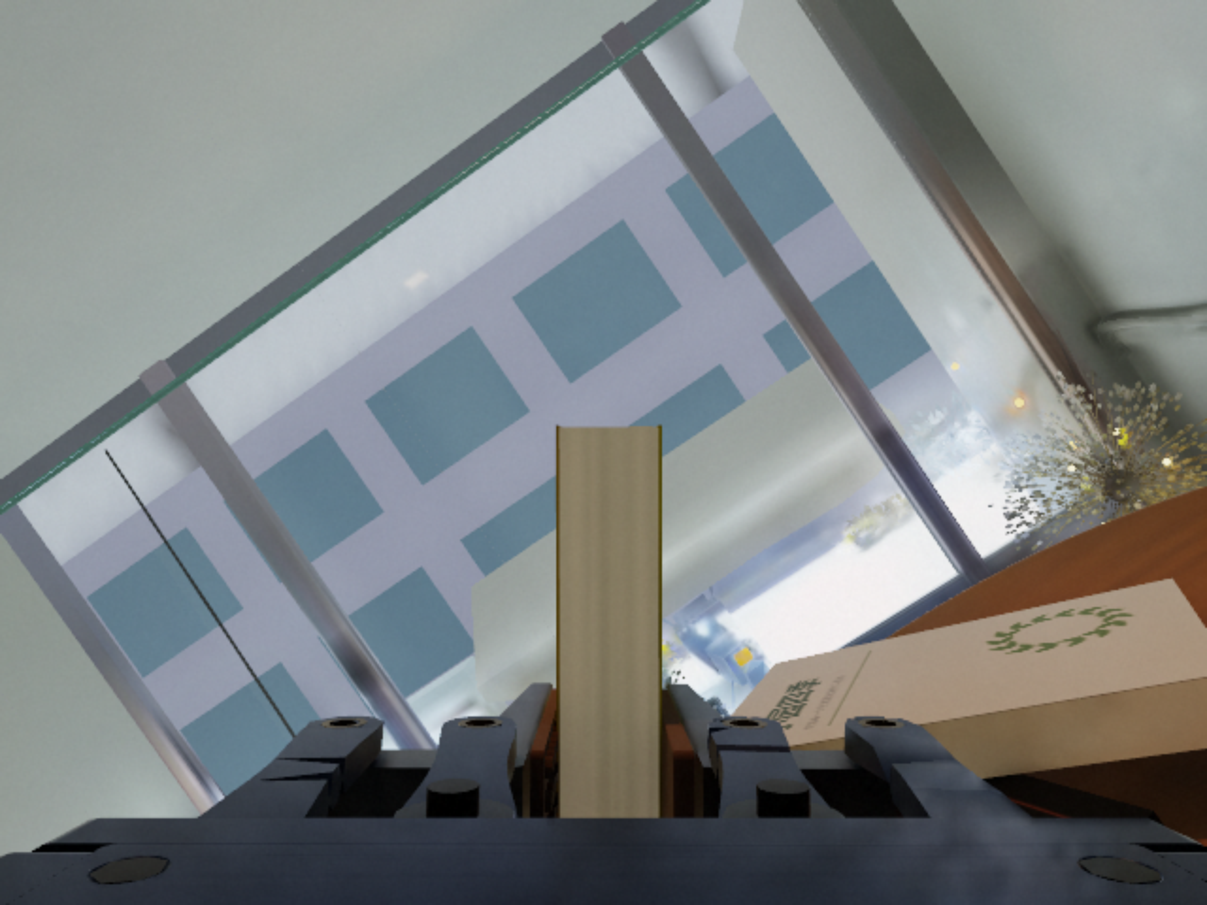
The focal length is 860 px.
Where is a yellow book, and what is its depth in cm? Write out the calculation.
Position in the image: (611, 707)
Opposite edges: (556, 621), (661, 621)
Size in the image = 661 - 556 = 105 px
Actual size ≈ 1.7 cm
Depth = focal length · actual size / size in the image = 860 · 1.7 / 105 = 13.9 cm
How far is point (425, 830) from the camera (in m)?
0.060
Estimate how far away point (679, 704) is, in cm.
15.4
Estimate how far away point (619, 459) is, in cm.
14.2
